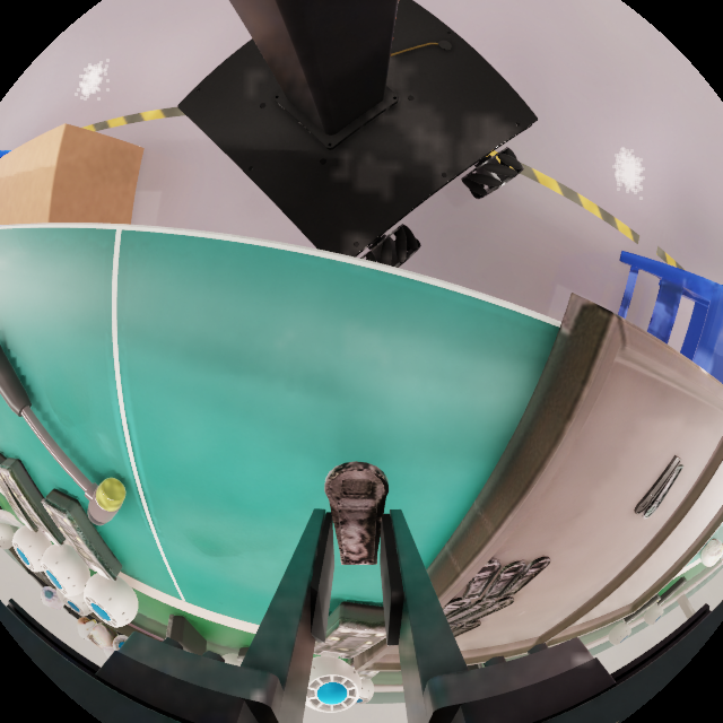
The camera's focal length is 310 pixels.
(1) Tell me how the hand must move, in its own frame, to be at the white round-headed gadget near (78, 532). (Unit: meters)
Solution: In gripper coordinates, the offset from the fingertips to the white round-headed gadget near (78, 532) is 0.243 m left, 0.086 m down and 0.055 m forward.
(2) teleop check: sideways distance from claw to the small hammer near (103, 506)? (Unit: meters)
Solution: The arm's lateral step to align the jaws with the small hammer near (103, 506) is 0.166 m left.
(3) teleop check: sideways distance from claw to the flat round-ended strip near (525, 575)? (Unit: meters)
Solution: The arm's lateral step to align the jaws with the flat round-ended strip near (525, 575) is 0.125 m right.
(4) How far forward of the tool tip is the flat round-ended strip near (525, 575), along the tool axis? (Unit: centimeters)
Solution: To be level with the flat round-ended strip near (525, 575), the gripper must still advance 7.0 cm.
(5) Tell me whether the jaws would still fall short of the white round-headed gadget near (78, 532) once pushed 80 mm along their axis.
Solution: nope
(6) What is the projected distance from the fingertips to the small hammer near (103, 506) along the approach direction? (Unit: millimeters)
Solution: To be level with the small hammer near (103, 506), the gripper must still advance 35 mm.
